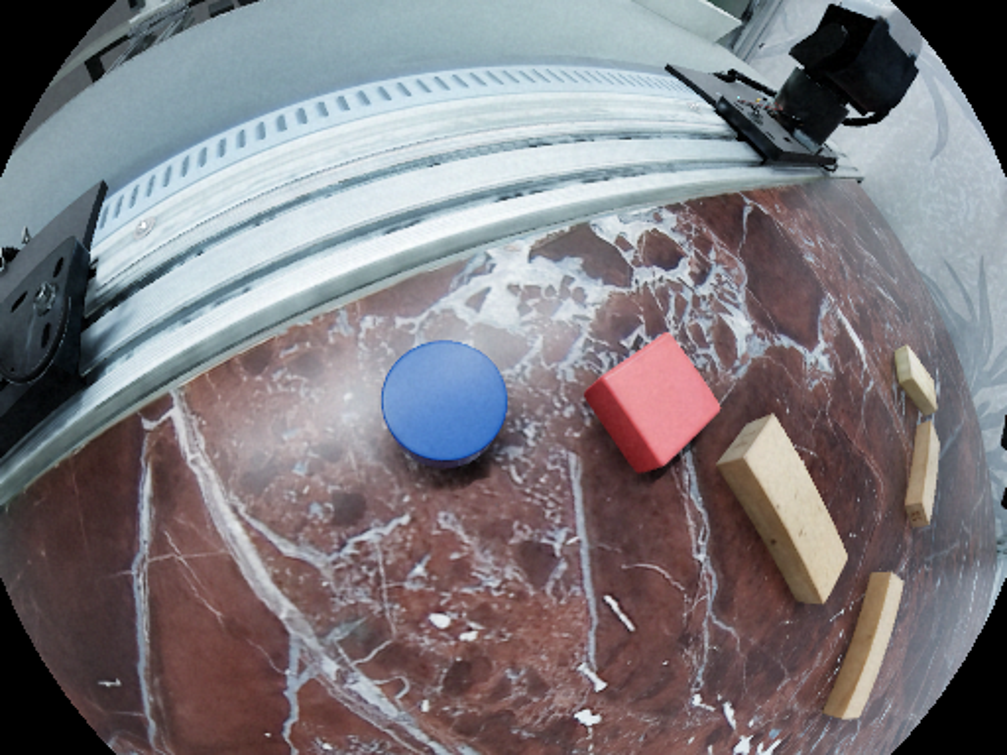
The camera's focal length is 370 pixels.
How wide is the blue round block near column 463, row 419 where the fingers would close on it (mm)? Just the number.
31
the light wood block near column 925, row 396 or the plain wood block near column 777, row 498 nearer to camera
plain wood block
